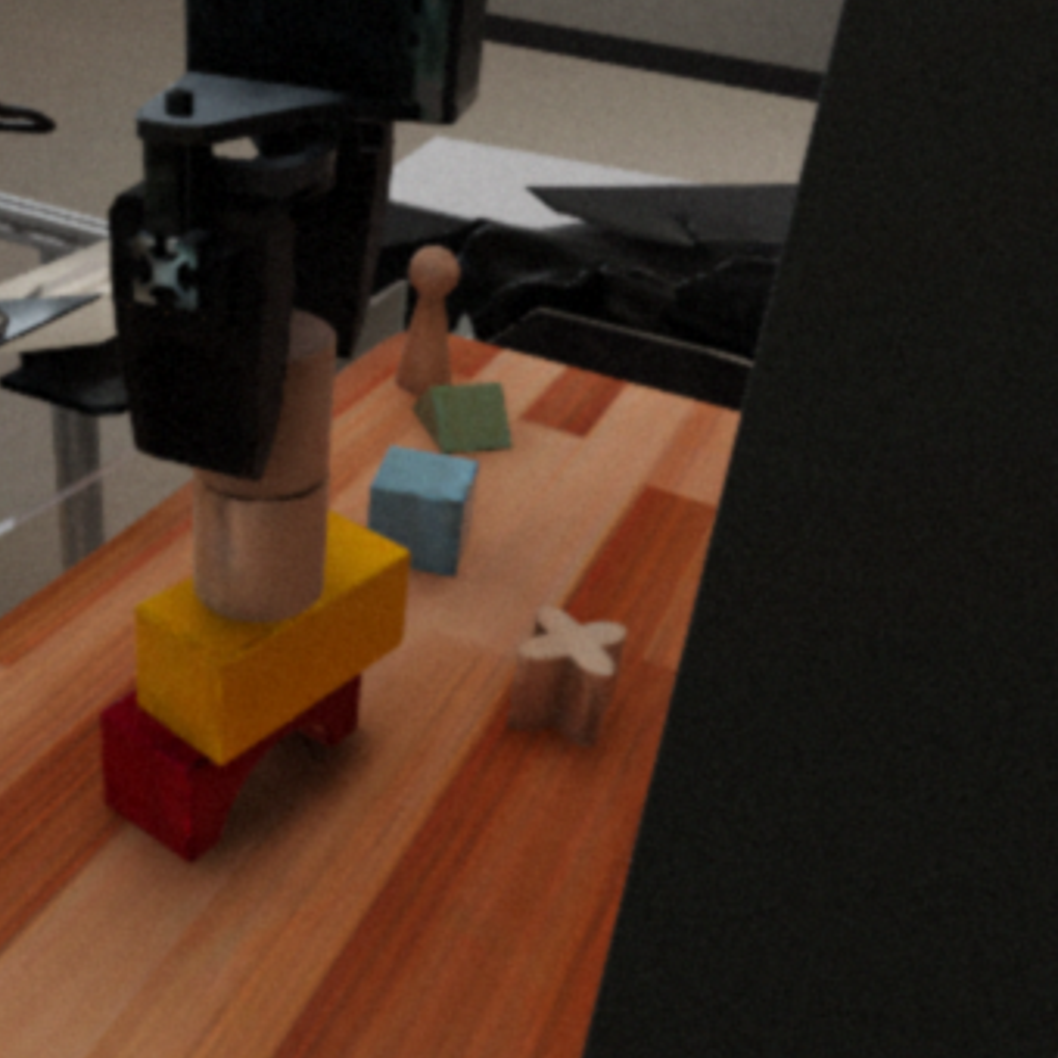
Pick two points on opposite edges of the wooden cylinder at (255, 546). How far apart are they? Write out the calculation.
Physical span: about 2.8 cm
Endpoints: (192, 546), (326, 546)
Span in the image = 326 - 192 = 134 px
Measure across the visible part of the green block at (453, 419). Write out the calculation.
Physical span: about 3.4 cm
Endpoints: (420, 422), (507, 415)
Span in the image = sqrt((507 - 420)^2 + (422 - 415)^2) = 87 px
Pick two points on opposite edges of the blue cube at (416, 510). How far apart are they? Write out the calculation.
Physical span: about 3.3 cm
Endpoints: (370, 502), (472, 520)
Span in the image = sqrt((472 - 370)^2 + (520 - 502)^2) = 104 px
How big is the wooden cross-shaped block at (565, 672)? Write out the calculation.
Physical span: about 2.9 cm
Endpoints: (552, 727), (578, 622)
Span in the image = sqrt((578 - 552)^2 + (727 - 622)^2) = 108 px
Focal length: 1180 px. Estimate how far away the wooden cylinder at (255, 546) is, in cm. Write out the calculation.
Depth = focal length * physical span / span in the image = 1180 * 2.8 / 134 = 24.7 cm
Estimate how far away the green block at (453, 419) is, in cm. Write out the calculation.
Depth = focal length * physical span / span in the image = 1180 * 3.4 / 87 = 46.1 cm
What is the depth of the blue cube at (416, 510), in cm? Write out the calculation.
Depth = focal length * physical span / span in the image = 1180 * 3.3 / 104 = 37.4 cm
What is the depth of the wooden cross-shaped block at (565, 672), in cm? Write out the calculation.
Depth = focal length * physical span / span in the image = 1180 * 2.9 / 108 = 31.7 cm
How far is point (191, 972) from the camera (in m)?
0.242
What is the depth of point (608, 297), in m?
0.651
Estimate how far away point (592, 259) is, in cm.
66.4
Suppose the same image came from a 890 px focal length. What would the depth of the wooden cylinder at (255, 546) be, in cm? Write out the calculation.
Depth = focal length * physical span / span in the image = 890 * 2.8 / 134 = 18.6 cm
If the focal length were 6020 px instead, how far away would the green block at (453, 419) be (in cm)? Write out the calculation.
Depth = focal length * physical span / span in the image = 6020 * 3.4 / 87 = 235.3 cm
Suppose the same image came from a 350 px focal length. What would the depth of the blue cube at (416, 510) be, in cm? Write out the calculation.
Depth = focal length * physical span / span in the image = 350 * 3.3 / 104 = 11.1 cm
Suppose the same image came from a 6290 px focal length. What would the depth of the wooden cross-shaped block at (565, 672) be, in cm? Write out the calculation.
Depth = focal length * physical span / span in the image = 6290 * 2.9 / 108 = 168.9 cm
